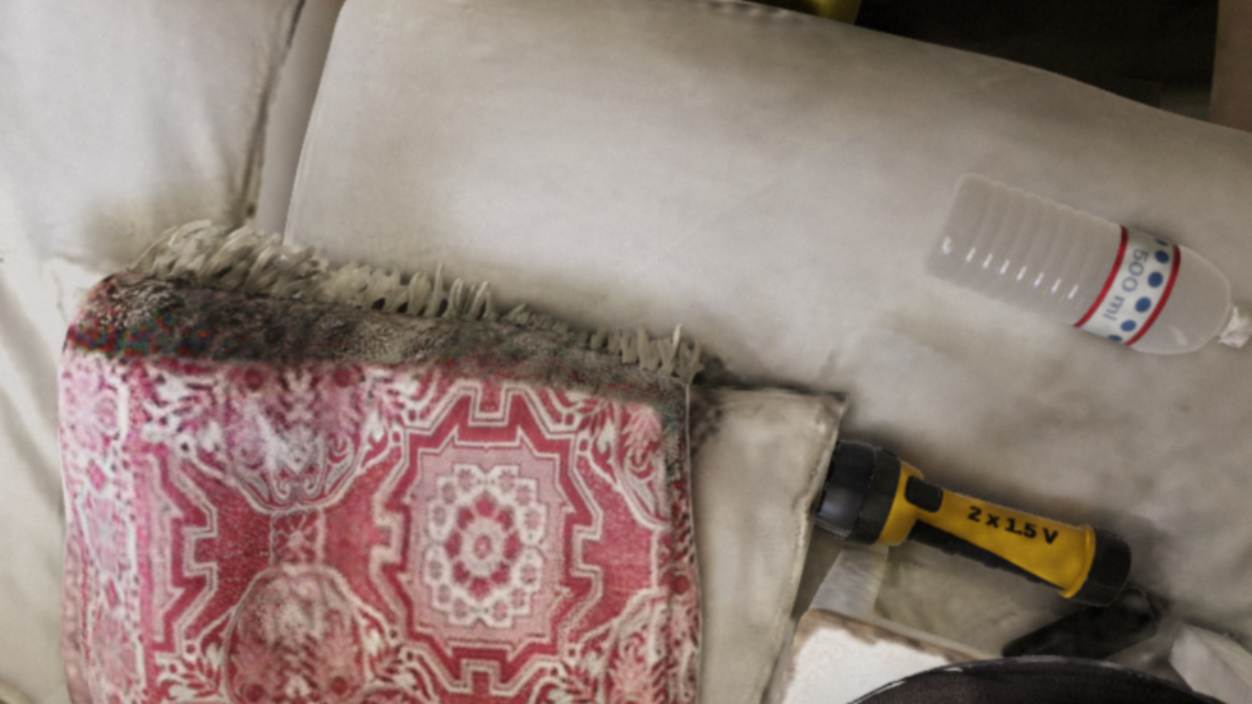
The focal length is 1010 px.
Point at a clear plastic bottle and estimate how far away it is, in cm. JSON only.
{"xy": [1036, 263], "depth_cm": 58.9}
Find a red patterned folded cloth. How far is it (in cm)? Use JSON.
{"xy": [528, 522], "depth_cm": 63.6}
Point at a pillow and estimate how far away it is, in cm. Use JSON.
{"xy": [773, 441], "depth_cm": 65.9}
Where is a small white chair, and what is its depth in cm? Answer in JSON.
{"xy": [816, 666], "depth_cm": 47.3}
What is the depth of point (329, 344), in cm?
62.3
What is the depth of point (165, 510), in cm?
59.9
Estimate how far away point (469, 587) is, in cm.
64.3
